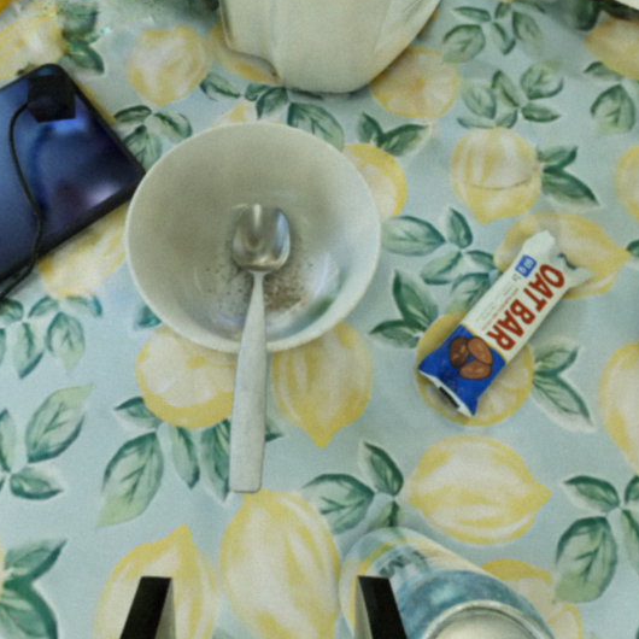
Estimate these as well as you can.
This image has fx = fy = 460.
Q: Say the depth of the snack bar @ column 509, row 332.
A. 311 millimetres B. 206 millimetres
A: A. 311 millimetres
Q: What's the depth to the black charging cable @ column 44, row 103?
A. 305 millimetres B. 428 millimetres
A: A. 305 millimetres
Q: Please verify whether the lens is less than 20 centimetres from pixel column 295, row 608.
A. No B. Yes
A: A. No
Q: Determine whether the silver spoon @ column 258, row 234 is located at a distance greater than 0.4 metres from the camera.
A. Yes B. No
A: B. No
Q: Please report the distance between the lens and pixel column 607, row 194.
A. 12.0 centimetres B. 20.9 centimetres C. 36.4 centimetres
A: C. 36.4 centimetres
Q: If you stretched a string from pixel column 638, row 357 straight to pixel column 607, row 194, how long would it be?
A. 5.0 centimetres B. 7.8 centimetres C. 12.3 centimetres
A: C. 12.3 centimetres
